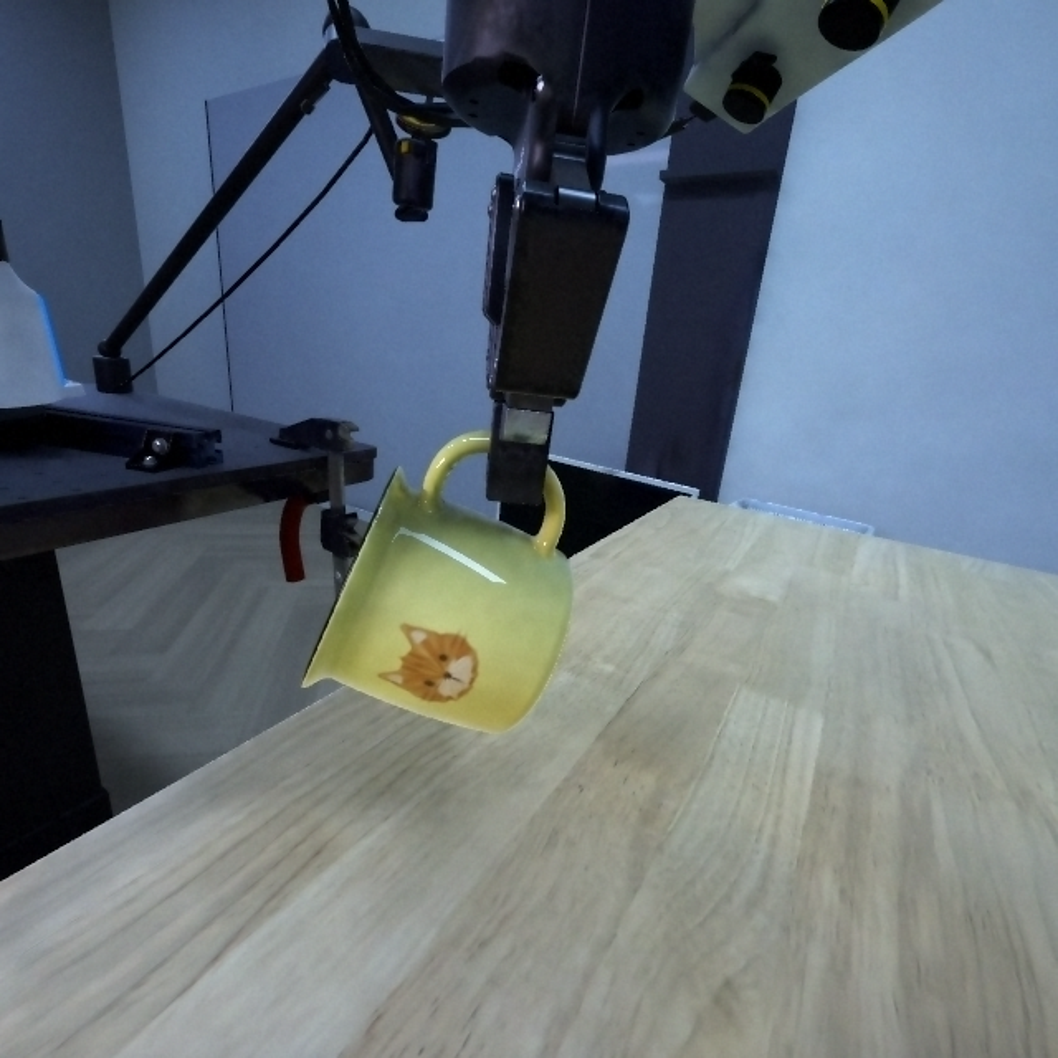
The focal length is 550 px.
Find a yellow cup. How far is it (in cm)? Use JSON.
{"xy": [407, 638], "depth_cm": 19.4}
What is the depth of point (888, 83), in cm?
133.4
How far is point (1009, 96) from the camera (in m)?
1.230
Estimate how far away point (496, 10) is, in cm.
14.5
